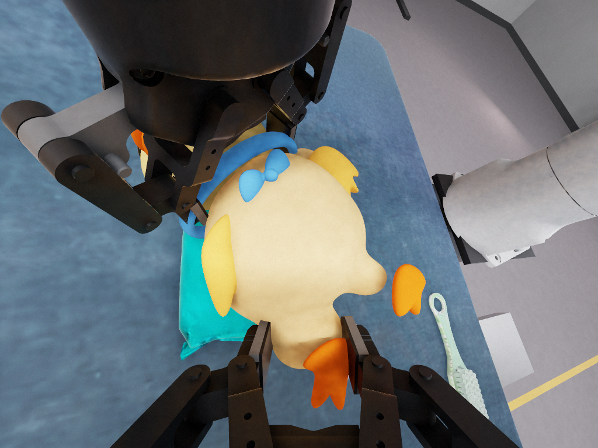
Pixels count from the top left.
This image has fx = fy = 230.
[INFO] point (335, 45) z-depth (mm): 124
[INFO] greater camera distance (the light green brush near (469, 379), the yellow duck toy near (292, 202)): light green brush
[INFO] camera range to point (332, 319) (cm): 14.5
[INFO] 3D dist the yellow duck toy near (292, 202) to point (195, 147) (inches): 2.1
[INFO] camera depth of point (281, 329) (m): 0.137
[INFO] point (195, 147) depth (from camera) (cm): 9.6
